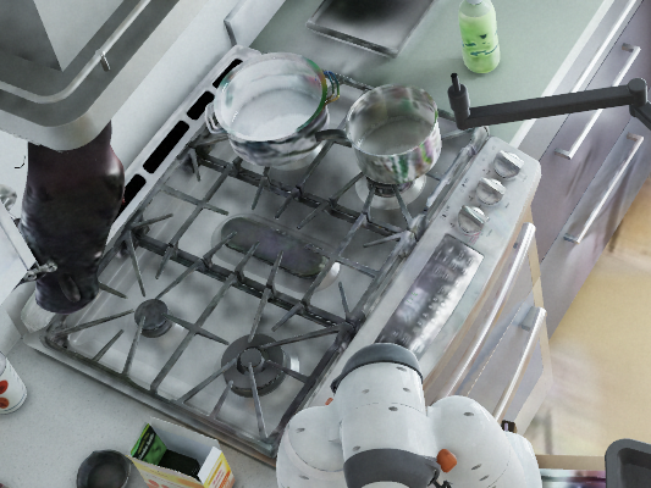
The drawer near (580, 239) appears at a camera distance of 337 centimeters.
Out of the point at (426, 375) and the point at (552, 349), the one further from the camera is the point at (552, 349).
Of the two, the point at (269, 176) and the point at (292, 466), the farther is the point at (269, 176).
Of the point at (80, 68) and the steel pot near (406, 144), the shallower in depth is the point at (80, 68).
